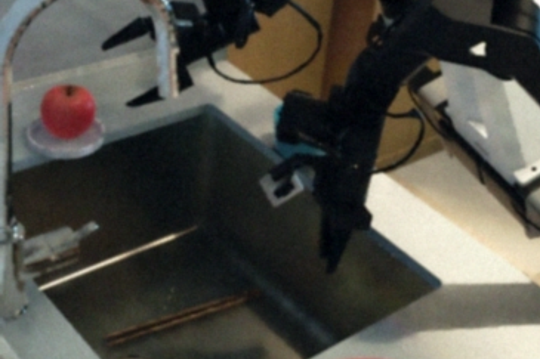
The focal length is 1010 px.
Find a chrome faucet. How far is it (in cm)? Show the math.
Pixel: (67, 238)
Edges: (67, 227), (78, 259)
Span in pixels = √((78 - 67)² + (259 - 227)²) = 34 px
Physical span ≈ 3.7 cm
Distance from the camera = focal length × physical span / span in pixels = 1010 × 3.7 / 34 = 109.9 cm
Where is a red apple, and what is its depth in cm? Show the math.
Pixel: (58, 114)
Edges: (40, 112), (96, 112)
Span in pixels = 96 - 40 = 56 px
Physical span ≈ 7.2 cm
Distance from the camera = focal length × physical span / span in pixels = 1010 × 7.2 / 56 = 129.9 cm
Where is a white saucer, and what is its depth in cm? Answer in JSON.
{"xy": [92, 144], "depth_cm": 138.6}
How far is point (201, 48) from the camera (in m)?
1.383
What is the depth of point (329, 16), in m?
2.703
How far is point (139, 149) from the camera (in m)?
1.472
